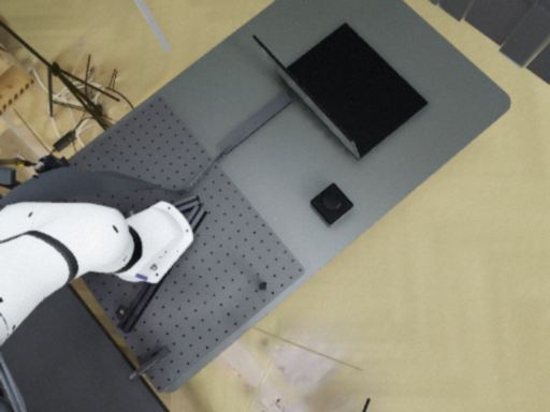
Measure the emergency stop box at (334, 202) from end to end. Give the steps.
Physical size ≈ 8.7 cm
Edges: (318, 216), (344, 194)
Size in pixels = √((344 − 318)² + (216 − 194)²) = 34 px
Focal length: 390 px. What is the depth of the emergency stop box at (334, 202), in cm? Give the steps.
Distance = focal length × physical size ÷ size in pixels = 390 × 8.7 ÷ 34 = 99.8 cm
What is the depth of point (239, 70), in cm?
113.0
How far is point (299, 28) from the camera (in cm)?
114.4
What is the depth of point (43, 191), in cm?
69.8
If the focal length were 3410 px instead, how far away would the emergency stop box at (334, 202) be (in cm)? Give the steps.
Distance = focal length × physical size ÷ size in pixels = 3410 × 8.7 ÷ 34 = 872.6 cm
